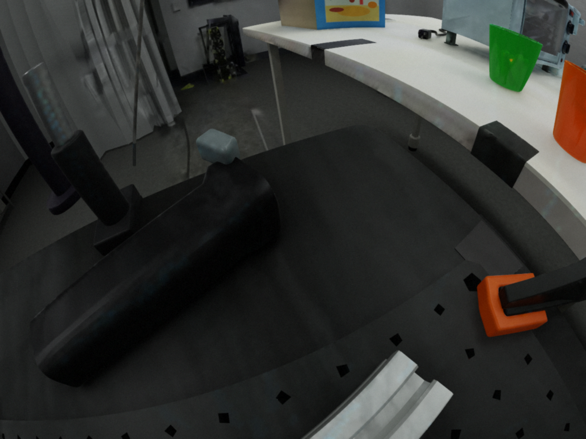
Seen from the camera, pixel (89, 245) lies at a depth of 15.9 cm.
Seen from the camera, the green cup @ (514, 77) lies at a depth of 20.6 cm.
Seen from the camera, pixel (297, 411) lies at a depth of 7.8 cm.
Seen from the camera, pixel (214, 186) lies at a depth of 12.7 cm.
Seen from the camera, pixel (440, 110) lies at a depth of 20.1 cm.
